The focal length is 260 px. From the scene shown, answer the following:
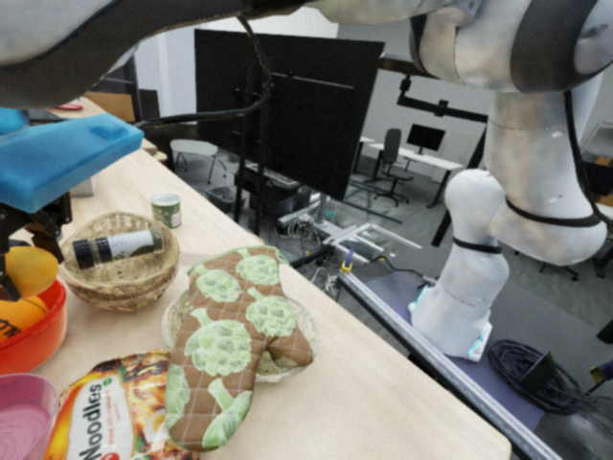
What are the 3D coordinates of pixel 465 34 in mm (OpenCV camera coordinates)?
(160, -197, 258)

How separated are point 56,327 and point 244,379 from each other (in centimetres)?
26.2

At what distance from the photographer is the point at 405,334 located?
61.9 centimetres

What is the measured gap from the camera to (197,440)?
0.791ft

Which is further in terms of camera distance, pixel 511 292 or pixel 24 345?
pixel 511 292

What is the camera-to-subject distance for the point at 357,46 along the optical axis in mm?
1243

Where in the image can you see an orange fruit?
(30,272)

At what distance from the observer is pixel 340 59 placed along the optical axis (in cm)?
131.3

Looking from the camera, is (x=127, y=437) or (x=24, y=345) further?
(x=24, y=345)

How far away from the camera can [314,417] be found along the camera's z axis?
1.113ft

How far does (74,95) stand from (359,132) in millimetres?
1372

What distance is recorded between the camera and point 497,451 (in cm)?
34.2

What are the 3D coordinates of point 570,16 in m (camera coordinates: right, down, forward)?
(0.197, -0.159, 0.191)

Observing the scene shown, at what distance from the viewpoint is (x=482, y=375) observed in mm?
559

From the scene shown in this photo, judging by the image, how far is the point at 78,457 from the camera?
0.236m

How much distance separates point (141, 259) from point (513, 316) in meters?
1.002

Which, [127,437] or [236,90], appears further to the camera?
[236,90]

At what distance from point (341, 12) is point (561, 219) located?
42.6 cm
